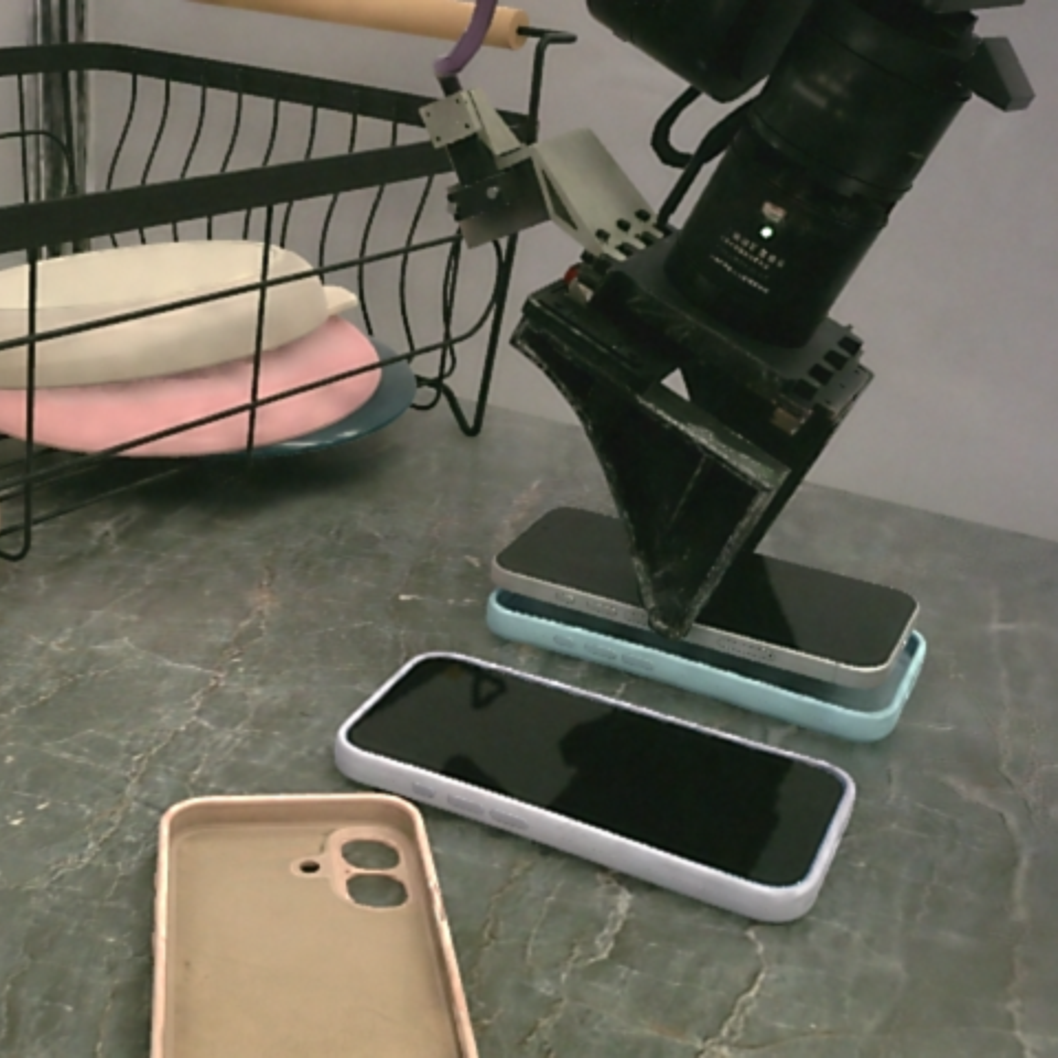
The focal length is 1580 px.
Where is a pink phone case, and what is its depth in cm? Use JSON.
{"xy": [364, 981], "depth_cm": 40.0}
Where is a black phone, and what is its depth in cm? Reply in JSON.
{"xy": [776, 607], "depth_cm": 56.4}
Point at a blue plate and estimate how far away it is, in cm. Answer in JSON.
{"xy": [386, 397], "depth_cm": 72.0}
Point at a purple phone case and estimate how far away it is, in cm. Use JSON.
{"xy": [631, 860], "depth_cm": 45.1}
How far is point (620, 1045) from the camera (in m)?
0.39
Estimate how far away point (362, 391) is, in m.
0.71
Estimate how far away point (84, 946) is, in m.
0.41
